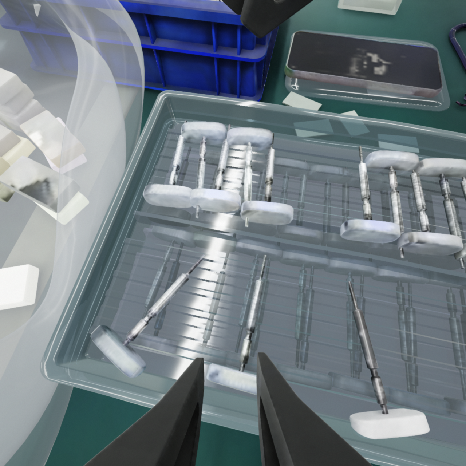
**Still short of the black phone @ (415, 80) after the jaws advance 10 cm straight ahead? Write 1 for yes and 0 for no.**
1

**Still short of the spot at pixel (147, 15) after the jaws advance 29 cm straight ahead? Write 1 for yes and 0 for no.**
0

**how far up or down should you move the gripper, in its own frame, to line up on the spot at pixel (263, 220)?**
up: 3.6 cm

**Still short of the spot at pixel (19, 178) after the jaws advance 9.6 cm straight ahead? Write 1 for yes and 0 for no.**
1

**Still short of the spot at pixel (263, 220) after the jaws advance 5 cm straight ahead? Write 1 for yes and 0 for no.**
1

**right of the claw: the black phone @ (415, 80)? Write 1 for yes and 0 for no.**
1

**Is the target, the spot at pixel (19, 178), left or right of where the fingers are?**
left

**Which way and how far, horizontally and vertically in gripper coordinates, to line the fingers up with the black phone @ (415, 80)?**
right: 19.6 cm, up: 16.0 cm

